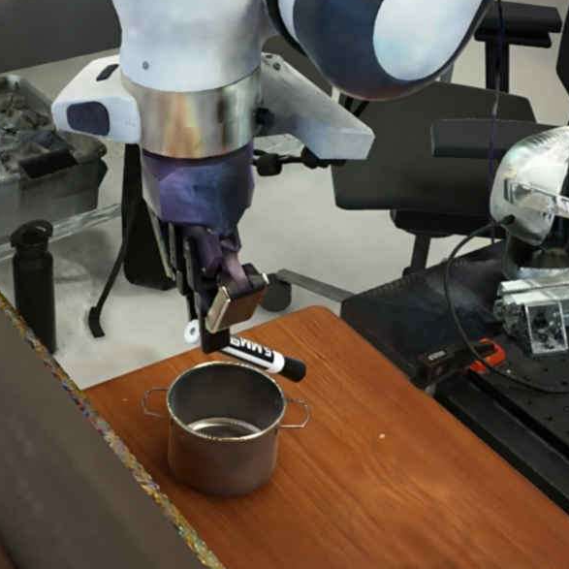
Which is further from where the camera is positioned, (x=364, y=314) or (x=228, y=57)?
(x=364, y=314)

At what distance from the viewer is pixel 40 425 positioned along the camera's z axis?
0.825 m

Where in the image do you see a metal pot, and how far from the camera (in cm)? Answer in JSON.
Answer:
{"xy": [233, 398], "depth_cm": 97.4}

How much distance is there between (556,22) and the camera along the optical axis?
209.7 cm

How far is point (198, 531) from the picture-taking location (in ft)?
2.913

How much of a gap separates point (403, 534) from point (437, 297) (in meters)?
0.365

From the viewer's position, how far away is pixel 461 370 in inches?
43.45

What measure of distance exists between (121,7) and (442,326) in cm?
60.8

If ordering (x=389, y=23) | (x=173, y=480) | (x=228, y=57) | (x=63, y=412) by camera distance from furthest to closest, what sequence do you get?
(x=173, y=480) > (x=63, y=412) > (x=228, y=57) > (x=389, y=23)

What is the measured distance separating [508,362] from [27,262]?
49.15 inches

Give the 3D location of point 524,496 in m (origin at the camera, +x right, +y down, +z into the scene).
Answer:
(0.201, 0.178, 0.949)

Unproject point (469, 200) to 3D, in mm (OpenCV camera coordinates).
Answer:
(298, -136, 1823)

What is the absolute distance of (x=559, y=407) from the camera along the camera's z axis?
105.7cm

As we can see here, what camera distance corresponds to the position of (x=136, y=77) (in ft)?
2.218

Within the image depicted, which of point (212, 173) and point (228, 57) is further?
point (212, 173)

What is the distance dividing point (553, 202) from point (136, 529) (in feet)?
1.885

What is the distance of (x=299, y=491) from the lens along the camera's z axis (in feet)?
3.057

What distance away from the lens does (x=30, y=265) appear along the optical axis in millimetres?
2133

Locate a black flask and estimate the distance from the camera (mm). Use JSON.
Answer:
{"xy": [40, 269], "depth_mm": 2140}
